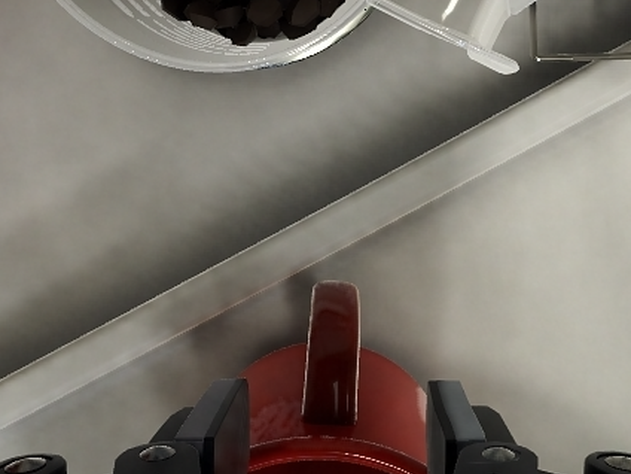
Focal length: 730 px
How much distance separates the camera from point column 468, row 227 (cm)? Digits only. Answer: 23.7
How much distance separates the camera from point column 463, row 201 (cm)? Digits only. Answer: 23.5
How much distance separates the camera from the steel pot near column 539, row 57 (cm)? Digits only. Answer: 19.6
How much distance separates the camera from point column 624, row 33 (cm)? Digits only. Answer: 22.6
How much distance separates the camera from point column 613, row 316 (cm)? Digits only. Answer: 24.3
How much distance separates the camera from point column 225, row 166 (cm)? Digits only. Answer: 24.0
